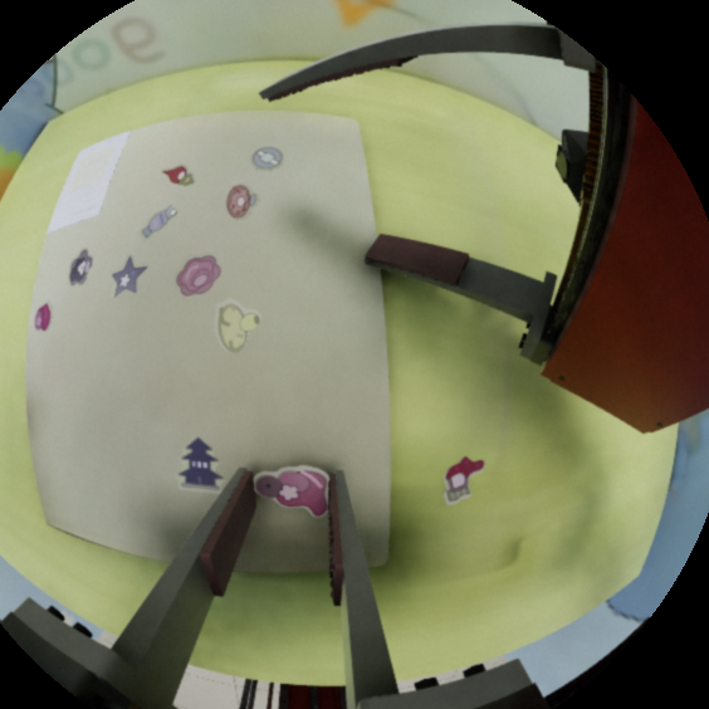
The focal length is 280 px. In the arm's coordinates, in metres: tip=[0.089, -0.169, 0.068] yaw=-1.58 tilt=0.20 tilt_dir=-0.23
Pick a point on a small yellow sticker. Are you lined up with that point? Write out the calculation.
Small yellow sticker: at (226, 316)
Going straight down, the gripper lands at: (294, 474)
Gap right in the picture: about -0.035 m
Gap up in the picture: about 0.081 m
Picture right, in the arm's axes = (cos(yaw), sin(yaw)) = (cos(-1.58), sin(-1.58)) = (-0.009, -1.000)
Picture up, in the arm's axes = (-sin(yaw), cos(yaw)) = (1.000, -0.009)
Move = gap right * picture right + gap up * picture up = -0.035 * (-0.009, -1.000) + 0.081 * (1.000, -0.009) = (0.081, 0.034) m
Target = tip + move = (0.089, -0.169) + (0.081, 0.034) = (0.170, -0.135) m
Distance to move = sqrt(0.081^2 + 0.034^2) = 0.088 m
Lined up (within 0.02 m)? 0.088 >= 0.02, so no
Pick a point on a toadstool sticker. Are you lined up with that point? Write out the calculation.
Toadstool sticker: at (460, 489)
Going straight down, the gripper lands at: (294, 474)
Gap right in the picture: about 0.100 m
Gap up in the picture: about -0.019 m
Picture right, in the arm's axes = (cos(yaw), sin(yaw)) = (cos(-1.58), sin(-1.58)) = (-0.009, -1.000)
Picture up, in the arm's axes = (-sin(yaw), cos(yaw)) = (1.000, -0.009)
Move = gap right * picture right + gap up * picture up = 0.100 * (-0.009, -1.000) + (-0.019) * (1.000, -0.009) = (-0.020, -0.100) m
Target = tip + move = (0.089, -0.169) + (-0.020, -0.100) = (0.069, -0.269) m
Distance to move = sqrt((-0.020)^2 + (-0.100)^2) = 0.102 m
Lined up (within 0.02 m)? 0.102 >= 0.02, so no
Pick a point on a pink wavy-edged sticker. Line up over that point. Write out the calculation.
Pink wavy-edged sticker: at (199, 265)
Going straight down, the gripper lands at: (294, 474)
Gap right in the picture: about -0.054 m
Gap up in the picture: about 0.110 m
Picture right, in the arm's axes = (cos(yaw), sin(yaw)) = (cos(-1.58), sin(-1.58)) = (-0.009, -1.000)
Picture up, in the arm's axes = (-sin(yaw), cos(yaw)) = (1.000, -0.009)
Move = gap right * picture right + gap up * picture up = -0.054 * (-0.009, -1.000) + 0.110 * (1.000, -0.009) = (0.110, 0.053) m
Target = tip + move = (0.089, -0.169) + (0.110, 0.053) = (0.199, -0.116) m
Distance to move = sqrt(0.110^2 + 0.053^2) = 0.122 m
Already lined up (within 0.02 m)? 0.122 >= 0.02, so no
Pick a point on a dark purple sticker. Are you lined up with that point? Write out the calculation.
Dark purple sticker: at (203, 459)
Going straight down, the gripper lands at: (294, 474)
Gap right in the picture: about -0.048 m
Gap up in the picture: about 0.007 m
Picture right, in the arm's axes = (cos(yaw), sin(yaw)) = (cos(-1.58), sin(-1.58)) = (-0.009, -1.000)
Picture up, in the arm's axes = (-sin(yaw), cos(yaw)) = (1.000, -0.009)
Move = gap right * picture right + gap up * picture up = -0.048 * (-0.009, -1.000) + 0.007 * (1.000, -0.009) = (0.007, 0.048) m
Target = tip + move = (0.089, -0.169) + (0.007, 0.048) = (0.096, -0.121) m
Distance to move = sqrt(0.007^2 + 0.048^2) = 0.049 m
Lined up (within 0.02 m)? 0.049 >= 0.02, so no
